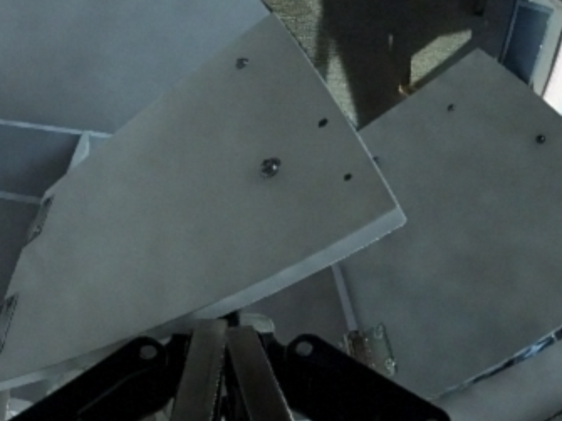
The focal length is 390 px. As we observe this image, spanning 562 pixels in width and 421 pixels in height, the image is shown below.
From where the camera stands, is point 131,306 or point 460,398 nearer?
point 131,306

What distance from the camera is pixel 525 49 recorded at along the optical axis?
4.251ft

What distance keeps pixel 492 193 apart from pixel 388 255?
105 millimetres

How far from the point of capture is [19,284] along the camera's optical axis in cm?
20.9

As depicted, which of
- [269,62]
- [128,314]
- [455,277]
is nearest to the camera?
[128,314]

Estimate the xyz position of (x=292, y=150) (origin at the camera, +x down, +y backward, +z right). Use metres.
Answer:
(-0.021, -0.137, 0.004)

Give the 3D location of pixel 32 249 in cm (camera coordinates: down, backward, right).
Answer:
(3.1, -23.0, -16.8)

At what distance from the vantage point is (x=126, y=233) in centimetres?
16.9

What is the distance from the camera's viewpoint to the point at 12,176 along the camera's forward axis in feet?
1.270

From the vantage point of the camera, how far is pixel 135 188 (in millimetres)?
191

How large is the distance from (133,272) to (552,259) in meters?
0.279

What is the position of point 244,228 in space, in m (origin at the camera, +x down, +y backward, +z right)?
(0.006, -0.128, -0.012)

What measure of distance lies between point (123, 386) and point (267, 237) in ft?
0.204

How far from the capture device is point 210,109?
7.63 inches

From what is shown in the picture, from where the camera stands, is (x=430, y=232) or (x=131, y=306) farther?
(x=430, y=232)

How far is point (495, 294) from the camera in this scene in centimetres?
26.0

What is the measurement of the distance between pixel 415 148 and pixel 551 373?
0.803 ft

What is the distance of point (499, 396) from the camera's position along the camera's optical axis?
238mm

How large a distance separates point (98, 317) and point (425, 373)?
0.228 m

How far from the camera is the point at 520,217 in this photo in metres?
0.276

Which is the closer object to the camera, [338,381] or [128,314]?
[338,381]

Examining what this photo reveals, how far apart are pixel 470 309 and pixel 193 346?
23.5 centimetres

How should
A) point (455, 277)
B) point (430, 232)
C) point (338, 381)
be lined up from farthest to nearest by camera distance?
point (430, 232)
point (455, 277)
point (338, 381)
